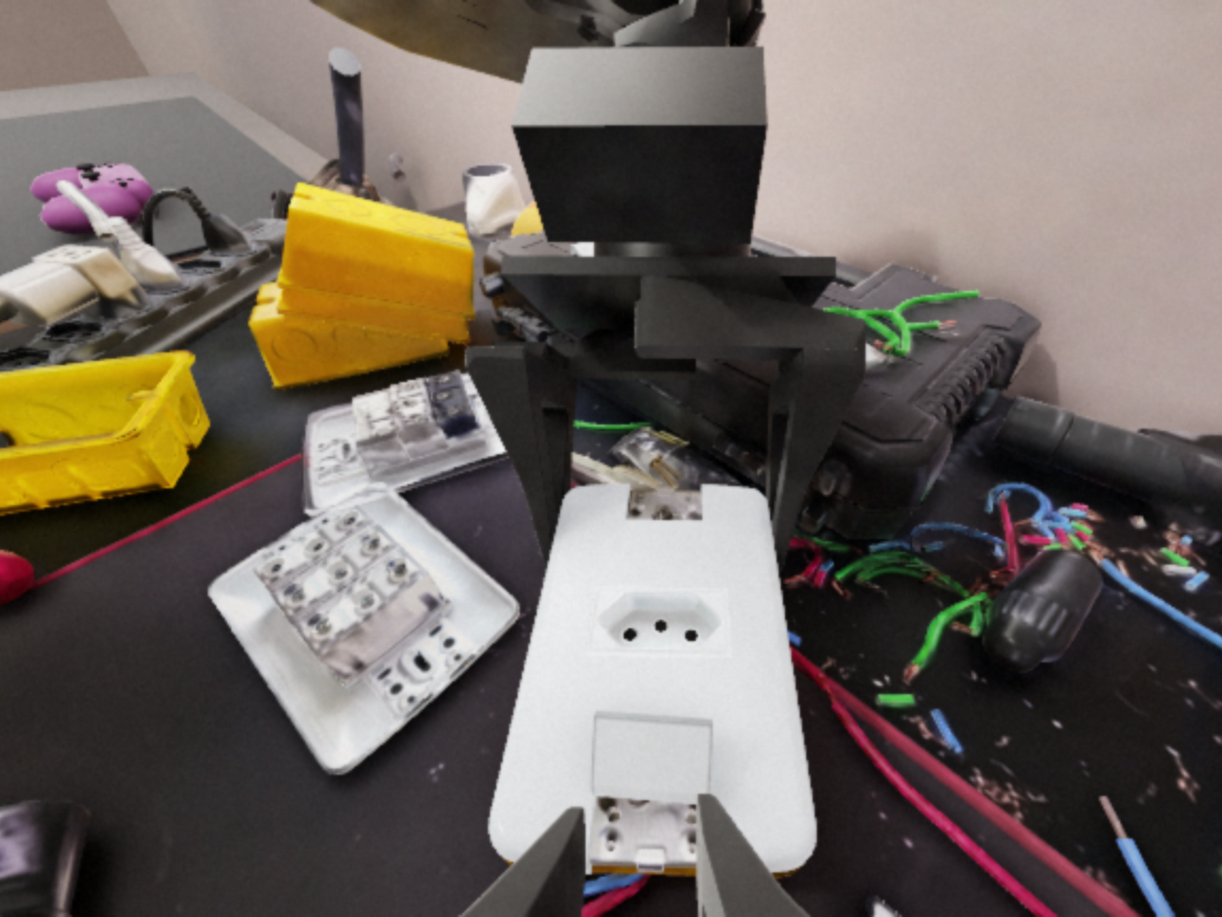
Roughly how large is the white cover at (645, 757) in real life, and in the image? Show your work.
True span ≈ 2.7 cm
Endpoints: (592, 753), (710, 762)
Span in the image = √((710 − 592)² + (762 − 753)²) = 118 px
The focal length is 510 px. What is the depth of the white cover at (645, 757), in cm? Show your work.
Distance = focal length × true span / span in the image = 510 × 2.7 / 118 = 11.7 cm
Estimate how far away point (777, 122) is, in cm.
33.8
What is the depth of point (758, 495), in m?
0.19
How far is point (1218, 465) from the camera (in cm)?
23.1
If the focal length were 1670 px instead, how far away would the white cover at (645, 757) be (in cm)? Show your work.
Distance = focal length × true span / span in the image = 1670 × 2.7 / 118 = 38.2 cm
